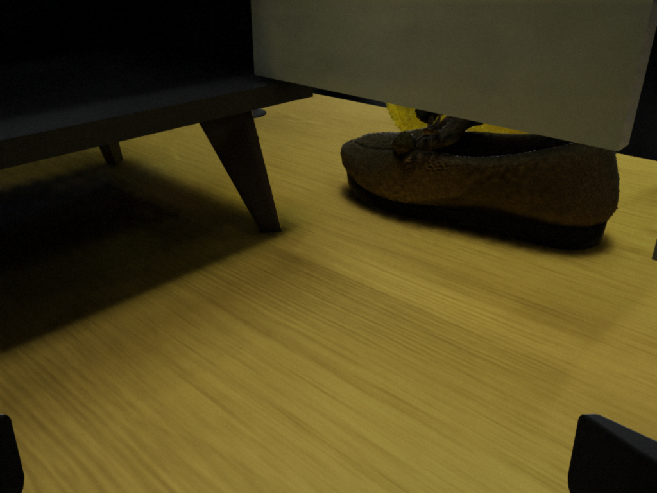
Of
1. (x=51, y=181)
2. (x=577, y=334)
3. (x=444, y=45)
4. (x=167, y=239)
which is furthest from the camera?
(x=51, y=181)

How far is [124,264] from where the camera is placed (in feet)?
1.498

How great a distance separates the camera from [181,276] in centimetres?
43.8

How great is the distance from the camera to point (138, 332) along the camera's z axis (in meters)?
0.375

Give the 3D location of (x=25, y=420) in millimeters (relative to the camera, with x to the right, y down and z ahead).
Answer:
(-154, 89, 306)

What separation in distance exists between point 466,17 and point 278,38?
145mm

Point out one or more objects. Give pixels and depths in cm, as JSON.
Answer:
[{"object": "brown fuzzy shoe", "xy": [583, 198], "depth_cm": 43.9}]

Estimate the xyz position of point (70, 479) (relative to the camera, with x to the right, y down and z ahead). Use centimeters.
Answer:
(-11.7, 10.5, 27.2)

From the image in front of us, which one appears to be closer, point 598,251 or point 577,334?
point 577,334

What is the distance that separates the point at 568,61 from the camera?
288 mm

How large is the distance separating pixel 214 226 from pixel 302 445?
10.56 inches

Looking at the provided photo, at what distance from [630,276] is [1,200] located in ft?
1.812

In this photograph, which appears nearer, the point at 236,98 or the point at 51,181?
the point at 236,98

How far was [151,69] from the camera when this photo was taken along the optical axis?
1.569ft

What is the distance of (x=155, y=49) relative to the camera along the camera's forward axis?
566mm

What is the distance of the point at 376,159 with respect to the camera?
20.51 inches

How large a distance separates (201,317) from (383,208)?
213 millimetres

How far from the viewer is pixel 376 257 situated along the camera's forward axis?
0.462 m
